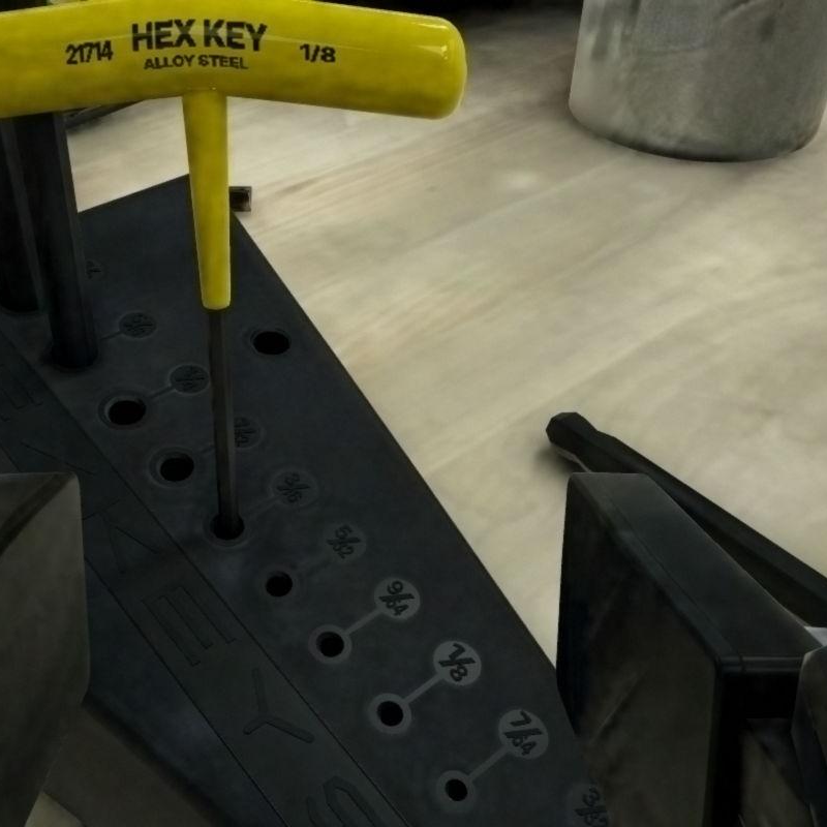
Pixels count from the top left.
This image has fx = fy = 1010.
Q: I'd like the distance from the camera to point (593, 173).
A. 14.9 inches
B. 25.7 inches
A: A.
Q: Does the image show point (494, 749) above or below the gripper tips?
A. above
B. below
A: B.
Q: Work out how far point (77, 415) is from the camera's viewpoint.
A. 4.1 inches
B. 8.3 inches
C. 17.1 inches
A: B.
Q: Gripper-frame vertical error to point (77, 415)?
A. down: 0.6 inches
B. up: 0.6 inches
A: A.
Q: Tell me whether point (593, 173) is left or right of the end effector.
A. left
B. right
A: B.
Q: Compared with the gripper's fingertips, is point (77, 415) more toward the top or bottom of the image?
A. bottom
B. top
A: B.
